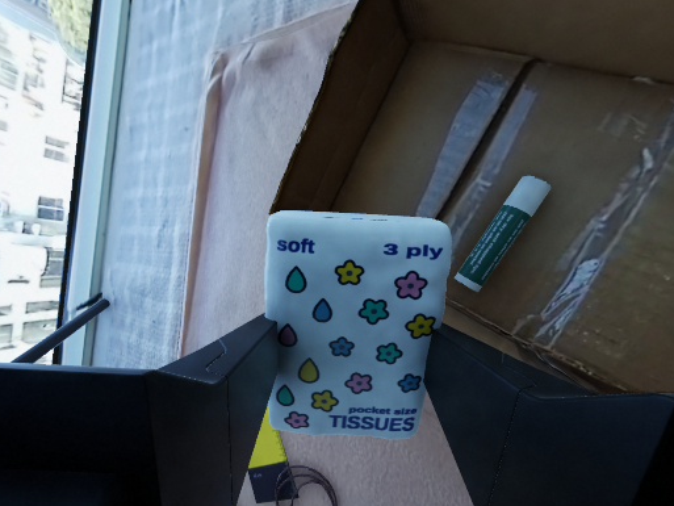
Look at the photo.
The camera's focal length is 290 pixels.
In this image, the depth of pixel [605, 57] is roughly 0.16 metres.
The distance between the camera and pixel [629, 208] comes out to 0.17 metres.
From the viewpoint of this photo, the green lip balm stick at [476, 275] is 0.18 metres away.
Relative to the camera, the white tissue pack at [333, 348] sits at a depth of 0.09 metres.
